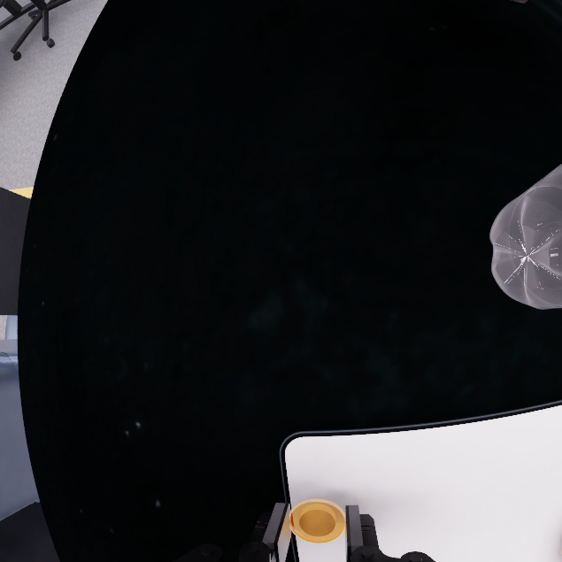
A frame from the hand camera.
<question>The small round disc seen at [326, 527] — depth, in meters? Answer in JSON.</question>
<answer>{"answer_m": 0.140}</answer>
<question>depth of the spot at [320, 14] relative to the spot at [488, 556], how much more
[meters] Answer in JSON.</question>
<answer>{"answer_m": 0.059}</answer>
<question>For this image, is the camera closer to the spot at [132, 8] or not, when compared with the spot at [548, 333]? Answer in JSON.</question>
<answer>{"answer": false}</answer>
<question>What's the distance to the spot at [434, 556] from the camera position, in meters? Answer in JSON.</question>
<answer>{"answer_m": 0.147}</answer>
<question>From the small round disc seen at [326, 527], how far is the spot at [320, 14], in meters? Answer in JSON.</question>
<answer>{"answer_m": 0.325}</answer>
